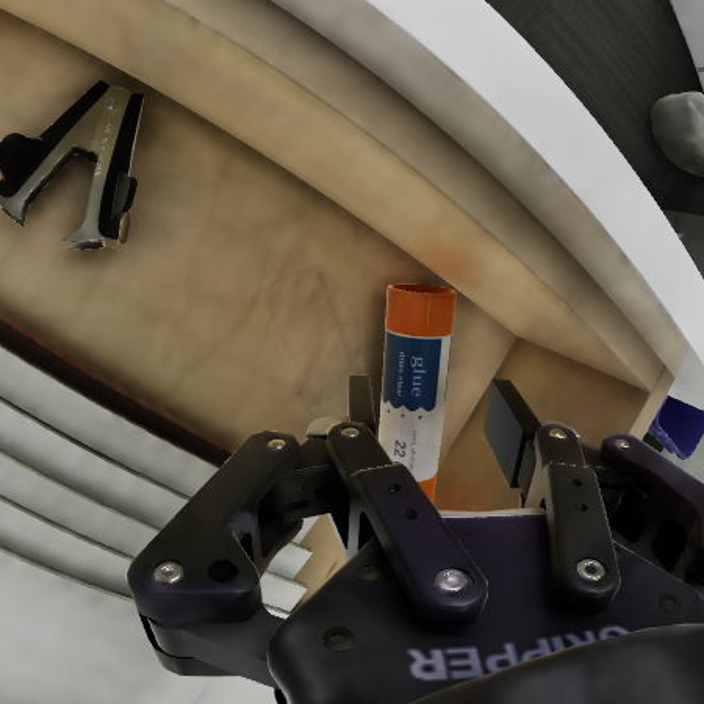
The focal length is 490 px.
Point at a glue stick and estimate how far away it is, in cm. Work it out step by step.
Location: (423, 413)
Edges: (381, 379), (447, 385)
Size in the image = √((447 − 381)² + (385 − 379)²) = 66 px
Real size ≈ 2.6 cm
Depth = focal length × real size ÷ size in the image = 490 × 2.6 ÷ 66 = 19.3 cm
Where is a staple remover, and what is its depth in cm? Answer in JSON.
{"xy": [104, 105], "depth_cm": 12.5}
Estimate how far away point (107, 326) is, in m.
0.160
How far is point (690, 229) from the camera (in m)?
1.051
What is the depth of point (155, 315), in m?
0.166
